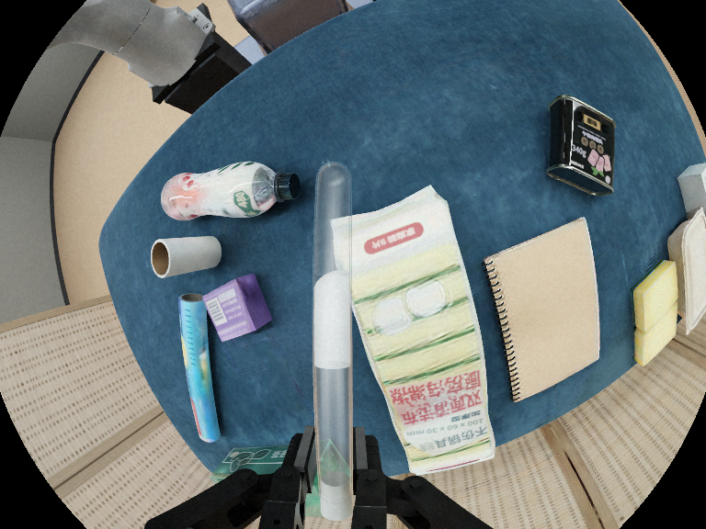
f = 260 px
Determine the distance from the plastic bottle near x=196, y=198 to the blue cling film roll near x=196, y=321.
approximately 17.8 cm
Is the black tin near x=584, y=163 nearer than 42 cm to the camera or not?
yes
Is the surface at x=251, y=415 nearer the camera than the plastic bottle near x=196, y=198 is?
no
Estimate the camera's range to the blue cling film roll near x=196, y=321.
approximately 32.6 cm
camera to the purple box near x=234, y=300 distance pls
approximately 29.3 cm
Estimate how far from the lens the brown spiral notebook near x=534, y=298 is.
approximately 24.9 cm
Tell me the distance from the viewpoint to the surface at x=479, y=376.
approximately 21.7 cm
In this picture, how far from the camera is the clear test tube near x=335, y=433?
approximately 11.0 cm
